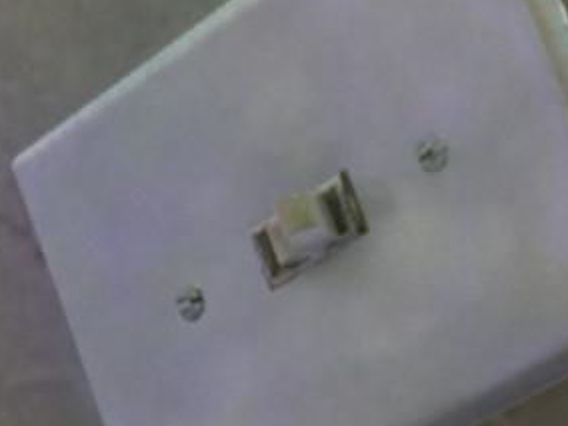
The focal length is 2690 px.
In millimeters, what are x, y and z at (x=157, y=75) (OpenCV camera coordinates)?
(-21, -23, 451)

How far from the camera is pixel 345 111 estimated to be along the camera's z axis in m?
0.425

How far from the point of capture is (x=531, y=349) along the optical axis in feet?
1.312

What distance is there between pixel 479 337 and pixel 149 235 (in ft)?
0.245

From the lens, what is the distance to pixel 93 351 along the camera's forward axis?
1.540 feet

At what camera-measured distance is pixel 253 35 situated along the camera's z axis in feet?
1.428

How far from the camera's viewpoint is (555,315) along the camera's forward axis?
39.6cm

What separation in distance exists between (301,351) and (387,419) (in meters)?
0.022

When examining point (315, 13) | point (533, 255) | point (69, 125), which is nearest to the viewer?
point (533, 255)

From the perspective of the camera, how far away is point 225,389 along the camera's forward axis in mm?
448

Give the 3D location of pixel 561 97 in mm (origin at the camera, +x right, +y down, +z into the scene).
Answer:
(40, -17, 392)

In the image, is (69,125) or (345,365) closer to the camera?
(345,365)

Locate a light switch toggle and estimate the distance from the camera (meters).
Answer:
[317,223], 0.416 meters

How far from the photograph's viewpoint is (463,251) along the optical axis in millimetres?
409

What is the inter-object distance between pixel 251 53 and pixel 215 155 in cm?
2.0

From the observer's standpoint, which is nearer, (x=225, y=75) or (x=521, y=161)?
(x=521, y=161)

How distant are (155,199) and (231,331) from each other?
2.7 centimetres

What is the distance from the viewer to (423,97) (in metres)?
0.413
